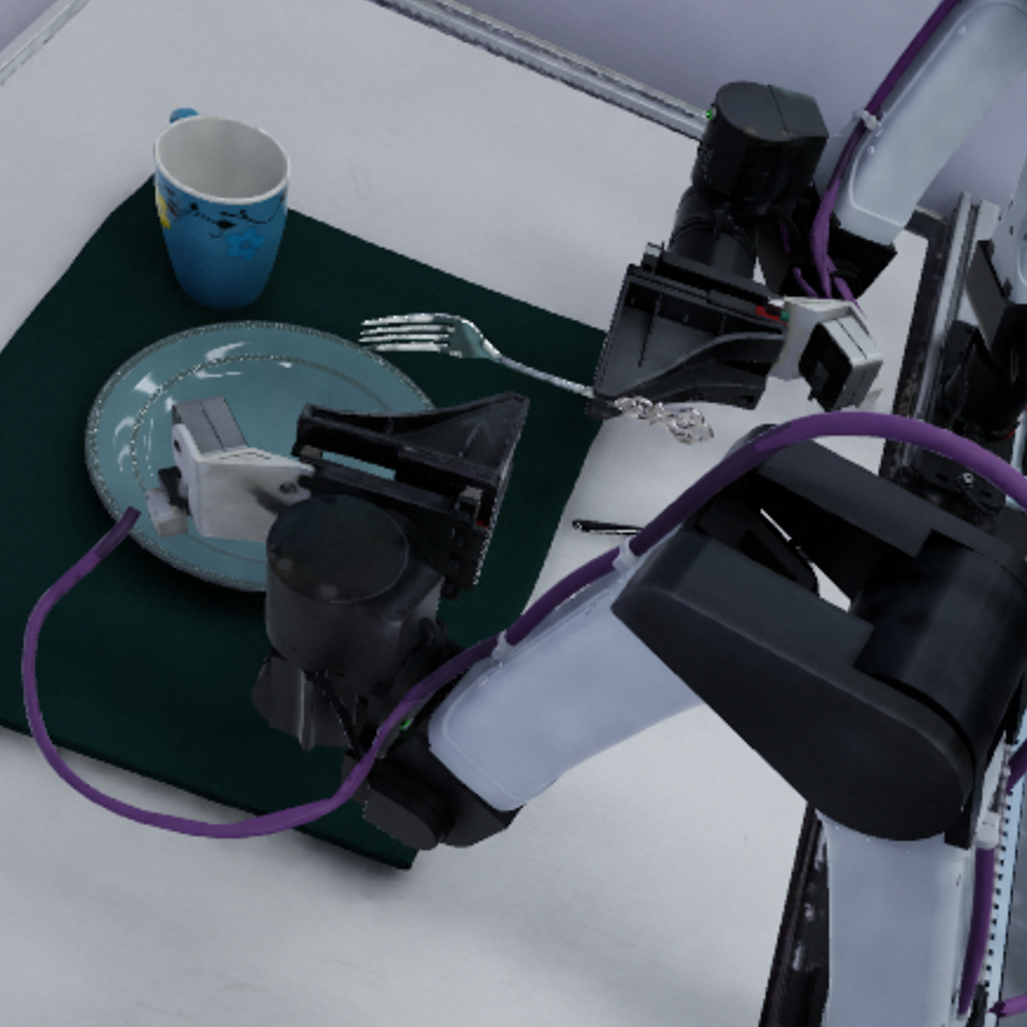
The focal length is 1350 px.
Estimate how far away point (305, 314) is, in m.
0.943
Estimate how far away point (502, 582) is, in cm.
86.4
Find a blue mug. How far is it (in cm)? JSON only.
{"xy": [227, 173], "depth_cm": 90.3}
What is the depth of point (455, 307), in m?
0.977
